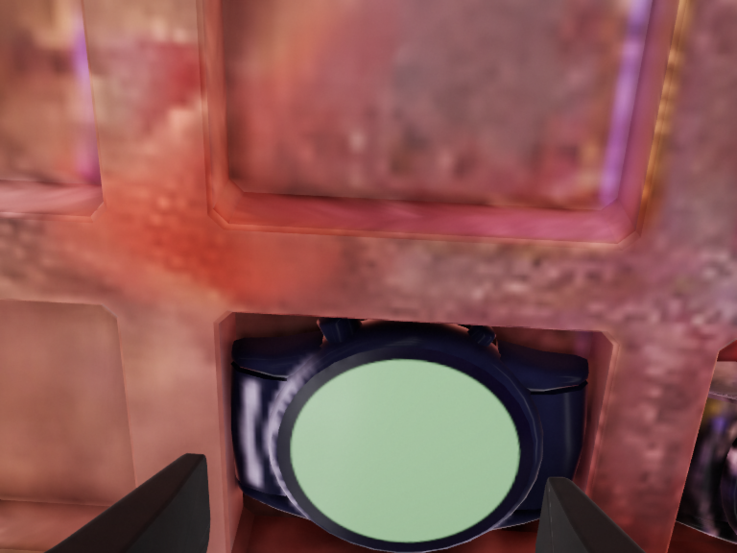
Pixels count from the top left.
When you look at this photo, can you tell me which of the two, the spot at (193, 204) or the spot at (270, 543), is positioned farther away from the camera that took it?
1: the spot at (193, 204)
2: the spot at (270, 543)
2
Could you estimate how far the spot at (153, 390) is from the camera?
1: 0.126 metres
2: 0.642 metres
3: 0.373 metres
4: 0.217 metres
1
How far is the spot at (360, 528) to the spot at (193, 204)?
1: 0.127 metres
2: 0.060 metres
2
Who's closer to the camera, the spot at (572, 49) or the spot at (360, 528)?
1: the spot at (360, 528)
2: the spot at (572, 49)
2
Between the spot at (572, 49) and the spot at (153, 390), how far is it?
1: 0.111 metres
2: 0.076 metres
2
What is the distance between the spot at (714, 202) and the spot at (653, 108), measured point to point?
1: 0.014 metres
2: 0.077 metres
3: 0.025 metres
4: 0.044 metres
1
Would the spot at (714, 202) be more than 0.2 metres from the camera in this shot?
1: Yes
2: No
2
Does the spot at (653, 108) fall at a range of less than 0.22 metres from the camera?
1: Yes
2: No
1
